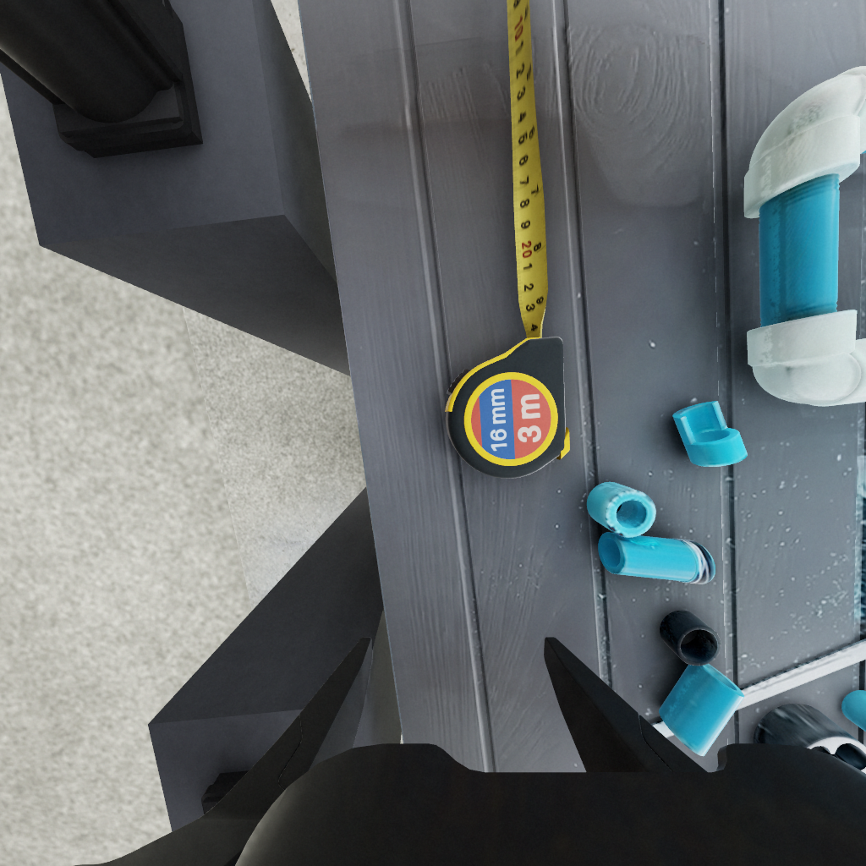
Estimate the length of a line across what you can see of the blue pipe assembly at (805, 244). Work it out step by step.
Actual size ≈ 13.1 cm
Endpoints: (805, 92), (805, 404)
Size in the image = 404 − 92 = 312 px
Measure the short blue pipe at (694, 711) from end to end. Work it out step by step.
Actual size ≈ 4.5 cm
Endpoints: (677, 738), (721, 673)
Size in the image = √((721 − 677)² + (738 − 673)²) = 78 px
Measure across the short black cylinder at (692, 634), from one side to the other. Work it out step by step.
Actual size ≈ 2.5 cm
Endpoints: (674, 652), (705, 622)
Size in the image = √((705 − 674)² + (652 − 622)²) = 43 px
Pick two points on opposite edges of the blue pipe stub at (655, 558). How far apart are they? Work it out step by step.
Actual size ≈ 2.1 cm
Endpoints: (654, 578), (658, 537)
Size in the image = √((658 − 654)² + (578 − 537)²) = 41 px
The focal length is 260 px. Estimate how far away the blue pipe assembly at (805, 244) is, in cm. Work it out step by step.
Distance = focal length × actual size ÷ size in the image = 260 × 13.1 ÷ 312 = 10.9 cm
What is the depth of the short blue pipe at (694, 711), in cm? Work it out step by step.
Distance = focal length × actual size ÷ size in the image = 260 × 4.5 ÷ 78 = 15.0 cm
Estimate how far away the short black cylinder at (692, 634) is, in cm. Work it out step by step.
Distance = focal length × actual size ÷ size in the image = 260 × 2.5 ÷ 43 = 15.1 cm
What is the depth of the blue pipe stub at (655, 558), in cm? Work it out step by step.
Distance = focal length × actual size ÷ size in the image = 260 × 2.1 ÷ 41 = 13.3 cm
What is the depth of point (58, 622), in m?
0.97
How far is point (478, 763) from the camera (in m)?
0.17
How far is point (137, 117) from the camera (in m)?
0.13
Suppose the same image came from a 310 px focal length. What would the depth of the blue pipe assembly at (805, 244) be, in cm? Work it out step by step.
Distance = focal length × actual size ÷ size in the image = 310 × 13.1 ÷ 312 = 13.0 cm
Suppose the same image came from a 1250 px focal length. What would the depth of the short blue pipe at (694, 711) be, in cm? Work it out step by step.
Distance = focal length × actual size ÷ size in the image = 1250 × 4.5 ÷ 78 = 72.1 cm
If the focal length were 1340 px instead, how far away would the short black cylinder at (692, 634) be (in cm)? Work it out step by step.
Distance = focal length × actual size ÷ size in the image = 1340 × 2.5 ÷ 43 = 77.9 cm
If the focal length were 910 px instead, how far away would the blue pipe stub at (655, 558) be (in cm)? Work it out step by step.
Distance = focal length × actual size ÷ size in the image = 910 × 2.1 ÷ 41 = 46.6 cm
